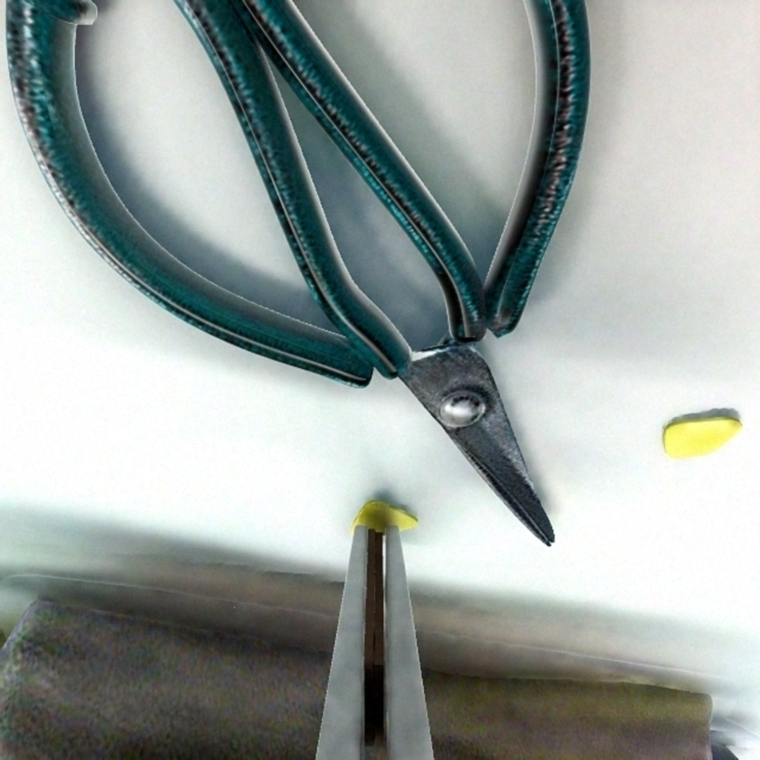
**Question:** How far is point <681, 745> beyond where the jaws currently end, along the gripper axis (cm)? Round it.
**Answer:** 2 cm.

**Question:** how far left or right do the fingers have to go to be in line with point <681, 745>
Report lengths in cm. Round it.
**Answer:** 12 cm to the right.

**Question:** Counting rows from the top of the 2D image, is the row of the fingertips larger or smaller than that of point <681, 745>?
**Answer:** Smaller.

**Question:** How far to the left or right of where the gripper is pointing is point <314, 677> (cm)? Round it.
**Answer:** 2 cm to the left.

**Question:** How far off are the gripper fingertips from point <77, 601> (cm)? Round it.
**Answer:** 11 cm.

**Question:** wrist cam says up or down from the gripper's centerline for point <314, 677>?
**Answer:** Down.

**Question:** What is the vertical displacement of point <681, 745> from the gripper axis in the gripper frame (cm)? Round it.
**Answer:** 11 cm down.

